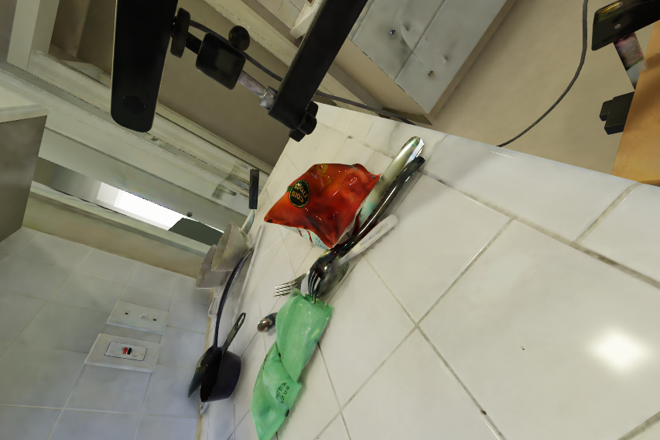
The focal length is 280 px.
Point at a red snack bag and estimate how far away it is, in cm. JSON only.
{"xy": [330, 194], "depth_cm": 33.7}
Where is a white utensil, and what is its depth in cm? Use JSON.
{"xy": [379, 228], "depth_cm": 29.4}
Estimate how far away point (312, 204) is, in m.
0.327
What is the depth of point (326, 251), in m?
0.356
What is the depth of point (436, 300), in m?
0.217
